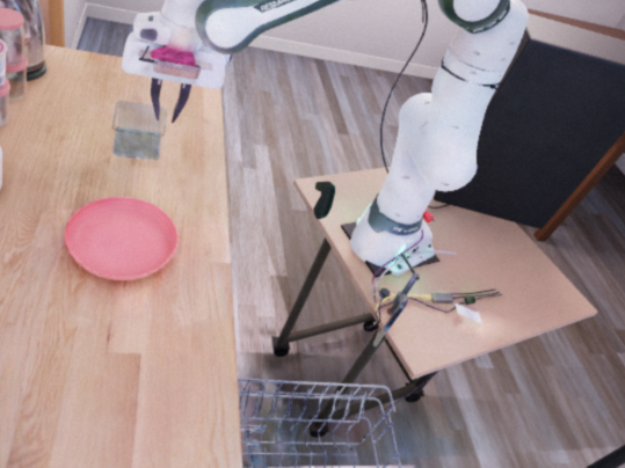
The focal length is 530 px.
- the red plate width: 0.196 m
